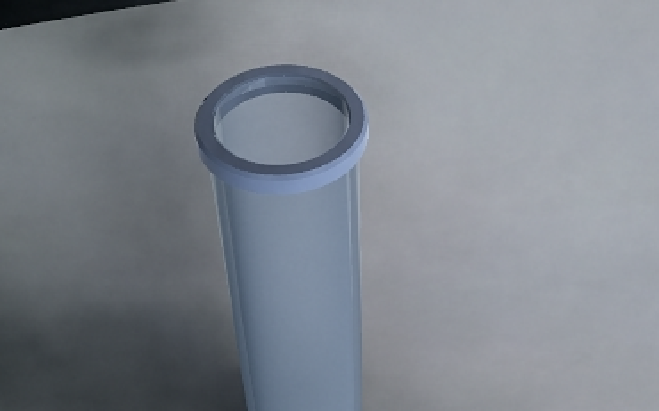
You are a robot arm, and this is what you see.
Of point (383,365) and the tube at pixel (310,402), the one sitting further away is point (383,365).
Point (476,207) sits 0.12 metres from the camera.
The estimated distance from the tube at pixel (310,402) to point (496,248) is 0.03 metres.
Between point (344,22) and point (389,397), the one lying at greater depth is point (389,397).
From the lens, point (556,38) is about 0.11 metres away.
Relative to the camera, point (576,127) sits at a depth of 0.11 metres.
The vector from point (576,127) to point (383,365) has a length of 0.05 metres.
